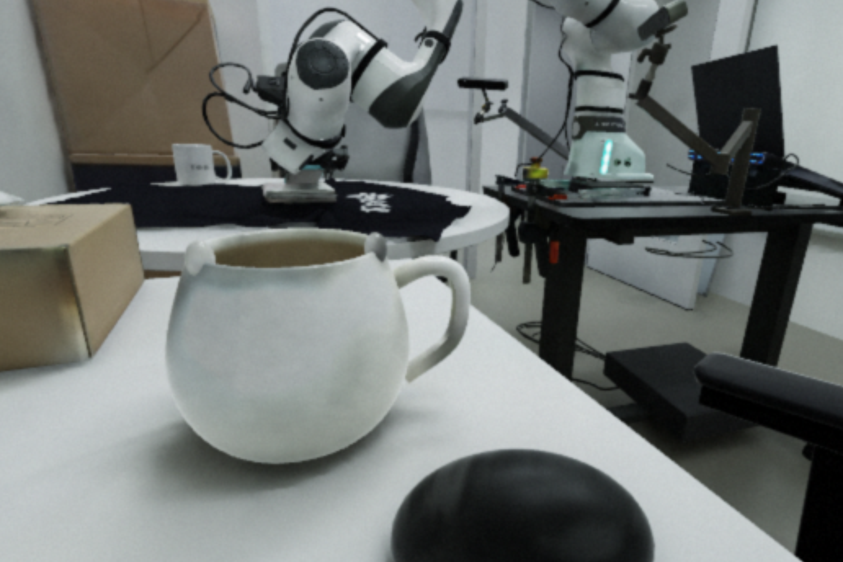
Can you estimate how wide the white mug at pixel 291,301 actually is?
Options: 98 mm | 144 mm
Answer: 144 mm
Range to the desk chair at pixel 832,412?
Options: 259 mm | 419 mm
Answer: 419 mm
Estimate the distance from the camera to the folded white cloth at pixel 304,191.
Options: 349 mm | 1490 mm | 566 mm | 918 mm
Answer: 918 mm
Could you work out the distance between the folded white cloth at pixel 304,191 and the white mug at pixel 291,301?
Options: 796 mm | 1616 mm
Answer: 796 mm
